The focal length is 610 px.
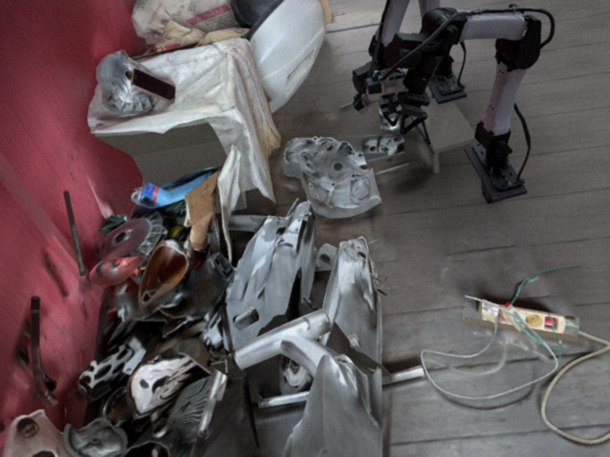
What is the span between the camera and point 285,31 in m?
2.091

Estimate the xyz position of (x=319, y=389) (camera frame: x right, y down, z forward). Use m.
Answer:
(0.026, 0.291, 1.097)

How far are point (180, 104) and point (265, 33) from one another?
0.440 metres

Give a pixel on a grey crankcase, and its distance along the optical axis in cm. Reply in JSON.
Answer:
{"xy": [345, 181], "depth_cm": 187.0}

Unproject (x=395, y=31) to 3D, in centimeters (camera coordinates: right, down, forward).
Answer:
(27.2, -58.9, 182.0)

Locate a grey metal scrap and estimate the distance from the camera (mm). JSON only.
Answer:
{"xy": [354, 398], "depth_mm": 1086}

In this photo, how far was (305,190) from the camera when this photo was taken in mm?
1932

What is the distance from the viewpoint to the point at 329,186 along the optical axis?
1.889 metres

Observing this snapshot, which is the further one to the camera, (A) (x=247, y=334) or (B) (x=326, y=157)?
(B) (x=326, y=157)

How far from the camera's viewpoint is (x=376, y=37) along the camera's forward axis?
1.853m

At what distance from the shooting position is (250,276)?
157.1 centimetres

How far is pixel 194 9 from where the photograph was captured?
91.53 inches

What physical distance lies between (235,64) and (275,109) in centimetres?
44.4

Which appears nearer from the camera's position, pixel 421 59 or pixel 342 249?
pixel 421 59

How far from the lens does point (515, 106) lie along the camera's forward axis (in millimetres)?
1586

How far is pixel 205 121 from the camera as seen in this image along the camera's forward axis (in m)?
1.671

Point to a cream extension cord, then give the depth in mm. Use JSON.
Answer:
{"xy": [572, 363], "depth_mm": 1433}

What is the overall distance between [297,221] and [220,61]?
64.4cm

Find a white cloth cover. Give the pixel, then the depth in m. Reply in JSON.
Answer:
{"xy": [226, 65], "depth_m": 1.792}

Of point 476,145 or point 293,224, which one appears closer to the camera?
point 293,224

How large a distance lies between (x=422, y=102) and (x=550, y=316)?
2.010 feet
